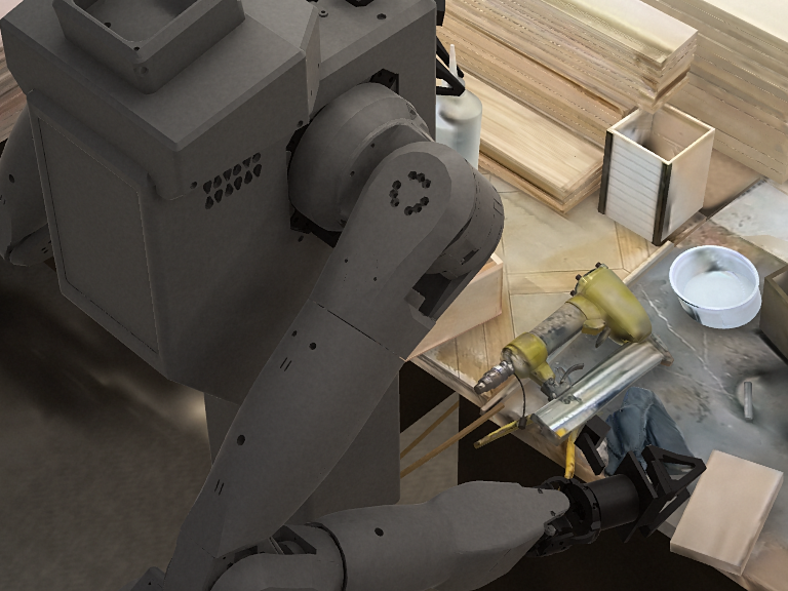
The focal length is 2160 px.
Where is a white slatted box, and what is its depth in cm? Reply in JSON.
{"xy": [653, 180], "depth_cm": 290.3}
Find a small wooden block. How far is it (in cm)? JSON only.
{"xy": [722, 501], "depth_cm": 261.9}
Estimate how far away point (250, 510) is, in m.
2.08
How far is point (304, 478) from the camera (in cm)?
208.7
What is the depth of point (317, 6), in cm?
215.7
